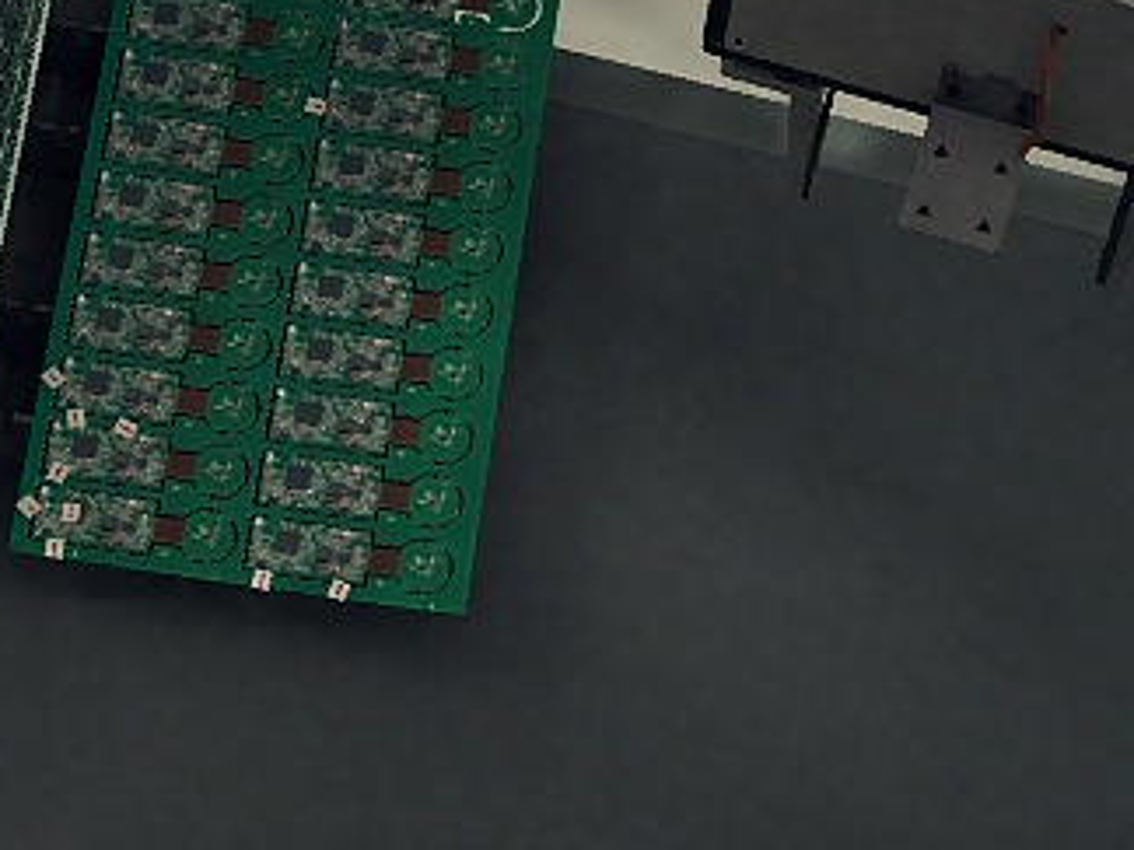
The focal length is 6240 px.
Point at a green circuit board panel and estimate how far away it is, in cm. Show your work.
Pixel: (341, 295)
Endpoints: (70, 226), (514, 295)
Size in the image = sqrt((514 - 70)^2 + (295 - 226)^2) = 449 px
True size ≈ 13.4 cm
Depth = focal length * true size / size in the image = 6240 * 13.4 / 449 = 186.2 cm
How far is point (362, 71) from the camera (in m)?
1.890
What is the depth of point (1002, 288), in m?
1.894
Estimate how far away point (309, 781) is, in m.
1.816
